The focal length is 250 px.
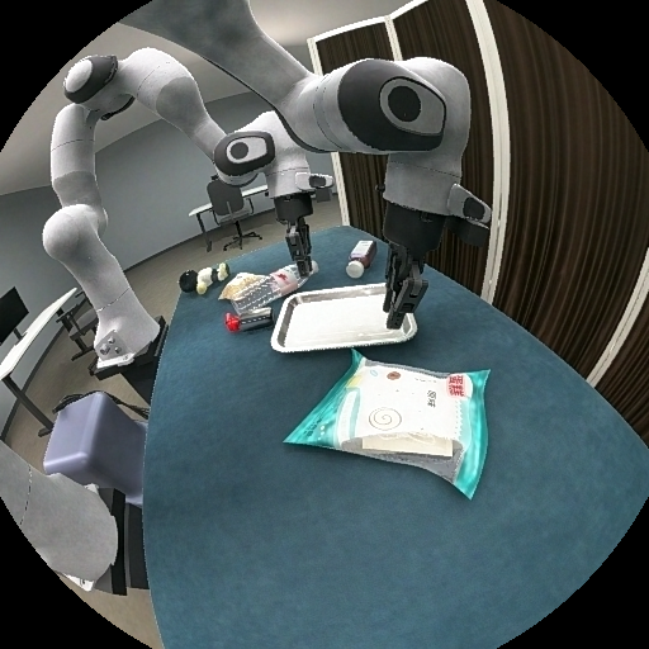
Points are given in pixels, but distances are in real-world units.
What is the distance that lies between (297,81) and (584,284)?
915 mm

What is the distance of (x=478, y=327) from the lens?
404 millimetres

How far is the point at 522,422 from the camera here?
0.247 metres

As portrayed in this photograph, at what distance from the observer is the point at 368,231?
130.9 cm

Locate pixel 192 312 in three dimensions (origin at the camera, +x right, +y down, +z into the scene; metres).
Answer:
(-0.372, -0.034, 0.643)

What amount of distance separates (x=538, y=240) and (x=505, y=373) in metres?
0.618

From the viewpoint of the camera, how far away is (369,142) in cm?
16.6

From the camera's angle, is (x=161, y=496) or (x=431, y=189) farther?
(x=161, y=496)

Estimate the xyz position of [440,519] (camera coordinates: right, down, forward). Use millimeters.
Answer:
(123, 206, 192)

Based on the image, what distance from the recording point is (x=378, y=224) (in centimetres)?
125.2

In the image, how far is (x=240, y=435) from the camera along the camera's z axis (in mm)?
324

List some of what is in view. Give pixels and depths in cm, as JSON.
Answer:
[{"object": "clear water bottle", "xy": [283, 276], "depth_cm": 57.3}, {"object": "metal tray", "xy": [327, 314], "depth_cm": 51.3}, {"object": "dark brown bottle", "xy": [369, 247], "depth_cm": 64.9}, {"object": "small black bottle", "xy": [252, 322], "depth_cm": 49.3}]

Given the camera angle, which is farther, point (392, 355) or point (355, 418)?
point (392, 355)

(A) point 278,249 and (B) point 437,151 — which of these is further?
(A) point 278,249

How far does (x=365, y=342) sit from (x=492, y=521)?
12.48 inches

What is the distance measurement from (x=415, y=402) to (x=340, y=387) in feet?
0.376

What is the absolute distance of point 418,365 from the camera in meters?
0.369

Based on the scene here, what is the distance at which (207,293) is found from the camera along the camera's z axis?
720 millimetres
